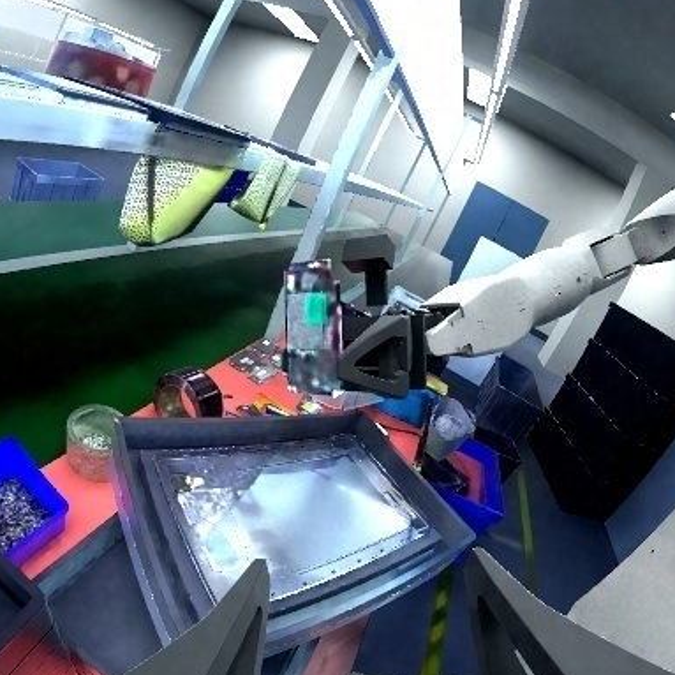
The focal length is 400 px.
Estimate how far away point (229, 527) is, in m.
0.274
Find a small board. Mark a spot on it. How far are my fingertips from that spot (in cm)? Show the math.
Where the fingertips would meet: at (368, 569), depth ≈ 10.1 cm
Small board: at (312, 353), depth ≈ 27.6 cm
Forward = object depth - fingertip depth = 27.6 - 10.1 = 17.5 cm
Right of the fingertips ≈ -3.2 cm
Down from the fingertips ≈ -4.1 cm
Straight-line distance = sqrt(forward^2 + right^2 + down^2) = sqrt(17.5^2 + (-3.2)^2 + (-4.1)^2) = 18.3 cm
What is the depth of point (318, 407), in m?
0.808
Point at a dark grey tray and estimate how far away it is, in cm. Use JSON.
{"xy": [155, 501], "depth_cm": 26.3}
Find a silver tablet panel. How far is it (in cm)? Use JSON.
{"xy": [341, 504], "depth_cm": 35.3}
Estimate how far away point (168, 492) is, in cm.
27.6
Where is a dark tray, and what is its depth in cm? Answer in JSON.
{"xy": [138, 571], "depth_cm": 22.6}
